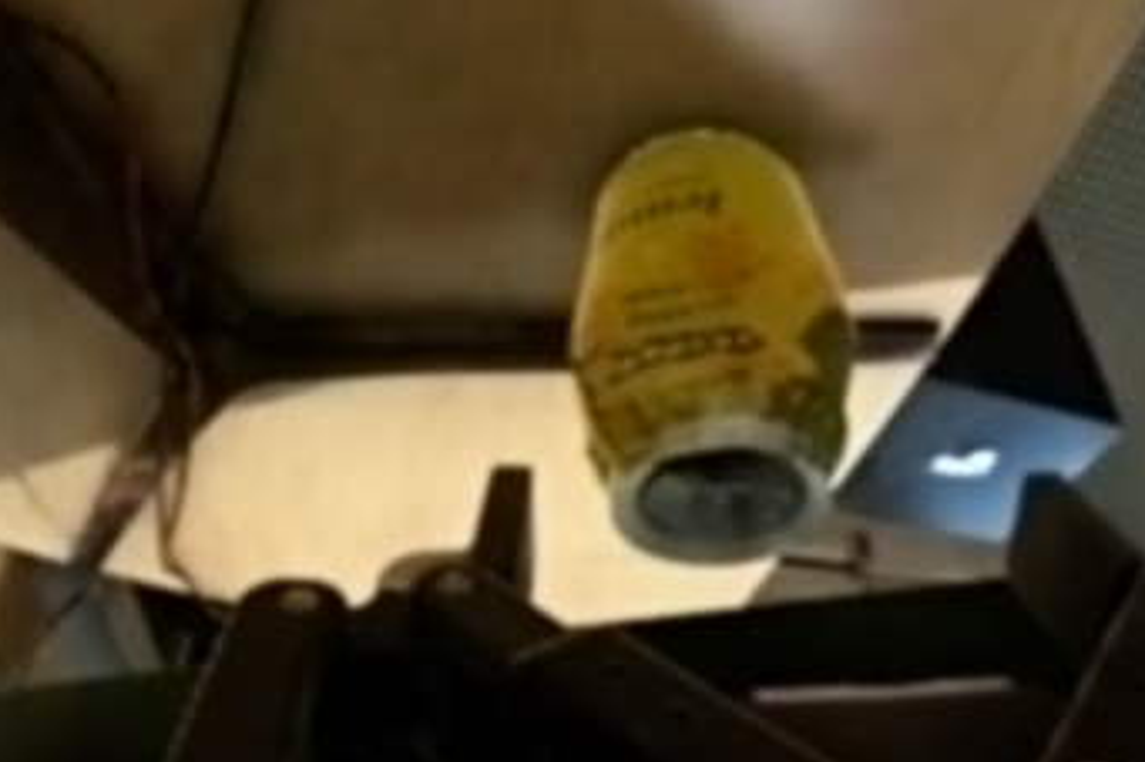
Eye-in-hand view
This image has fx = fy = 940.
the yellow can seen at column 723, row 246 real width (cm) = 7.5
the yellow can seen at column 723, row 246 depth (cm) = 24.6
length (the yellow can seen at column 723, row 246) (cm) = 12.5
